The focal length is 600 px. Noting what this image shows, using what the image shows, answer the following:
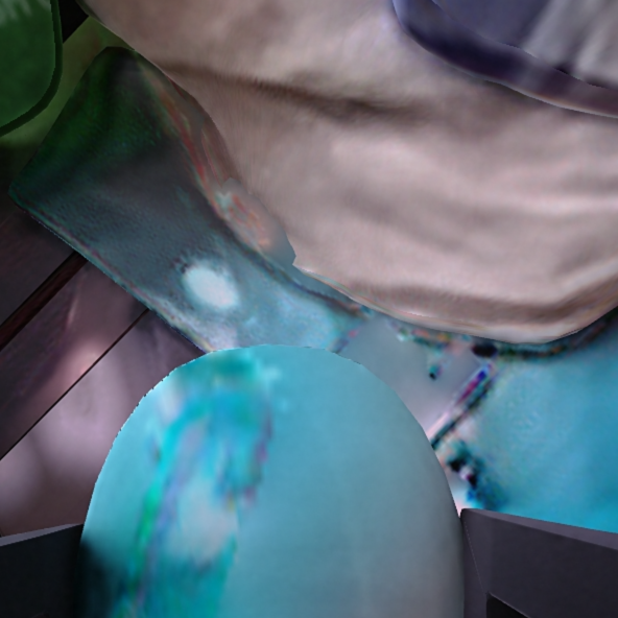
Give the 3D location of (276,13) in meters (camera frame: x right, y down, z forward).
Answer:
(-0.013, -0.113, 0.230)

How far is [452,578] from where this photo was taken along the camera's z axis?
9.1 cm

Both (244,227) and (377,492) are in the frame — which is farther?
(244,227)

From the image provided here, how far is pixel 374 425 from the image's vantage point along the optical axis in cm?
8.8

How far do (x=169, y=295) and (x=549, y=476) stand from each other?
19.6 cm

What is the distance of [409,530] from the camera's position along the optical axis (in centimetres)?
8.9

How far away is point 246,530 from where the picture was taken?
88 mm

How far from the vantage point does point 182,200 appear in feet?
1.037

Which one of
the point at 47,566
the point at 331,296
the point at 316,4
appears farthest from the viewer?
the point at 331,296

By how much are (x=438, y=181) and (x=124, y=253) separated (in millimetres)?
174

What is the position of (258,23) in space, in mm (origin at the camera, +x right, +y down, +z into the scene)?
(-20, -111, 234)

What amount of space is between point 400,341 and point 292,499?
18.3 centimetres

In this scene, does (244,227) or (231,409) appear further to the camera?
(244,227)

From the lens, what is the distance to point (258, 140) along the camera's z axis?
0.273 metres

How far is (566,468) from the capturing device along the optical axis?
0.809ft

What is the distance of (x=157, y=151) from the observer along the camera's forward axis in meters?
0.317

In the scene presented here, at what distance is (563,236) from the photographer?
213mm

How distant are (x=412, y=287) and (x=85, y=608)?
186 millimetres

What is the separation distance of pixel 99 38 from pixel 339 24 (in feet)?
0.616

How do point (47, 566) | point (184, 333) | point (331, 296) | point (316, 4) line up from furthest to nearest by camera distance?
point (184, 333)
point (331, 296)
point (316, 4)
point (47, 566)

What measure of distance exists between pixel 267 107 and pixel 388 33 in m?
0.064

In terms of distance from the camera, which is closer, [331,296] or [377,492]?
[377,492]

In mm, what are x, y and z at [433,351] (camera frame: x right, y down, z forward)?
(54, 18, 261)
